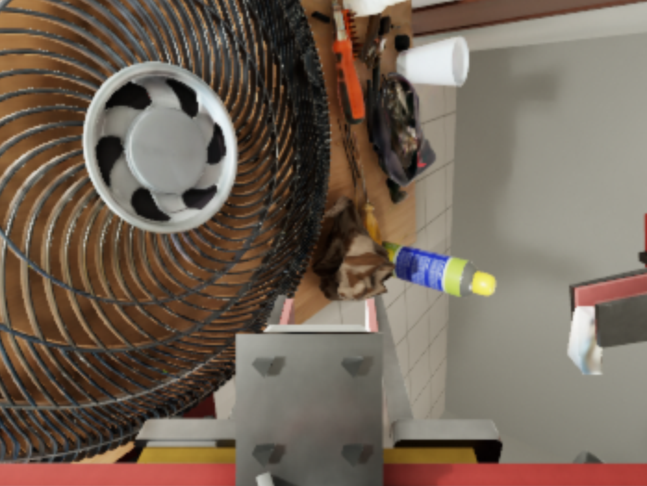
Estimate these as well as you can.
the crumpled cloth rag at <353, 256> distance along gripper axis (cm): 39.2
fingertips to the black fan at <171, 175> (cm): 20.2
the spot at <188, 26> ahead of fingertips along the gripper's pointing direction (cm): 20.5
left-right and up-down from the gripper axis to the spot at <188, 26> (cm; count right and down as positive): -11.3, -12.5
